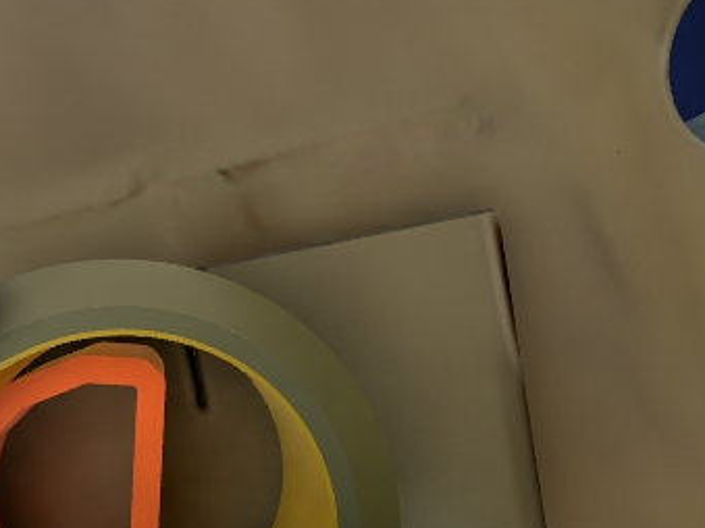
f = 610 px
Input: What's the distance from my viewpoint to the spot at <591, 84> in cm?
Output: approx. 18.3 centimetres
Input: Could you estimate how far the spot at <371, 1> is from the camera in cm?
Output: approx. 16.5 centimetres
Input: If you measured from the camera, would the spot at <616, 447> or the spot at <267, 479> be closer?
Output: the spot at <267, 479>
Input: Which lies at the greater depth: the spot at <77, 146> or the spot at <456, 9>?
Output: the spot at <456, 9>
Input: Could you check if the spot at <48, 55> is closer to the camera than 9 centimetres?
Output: no
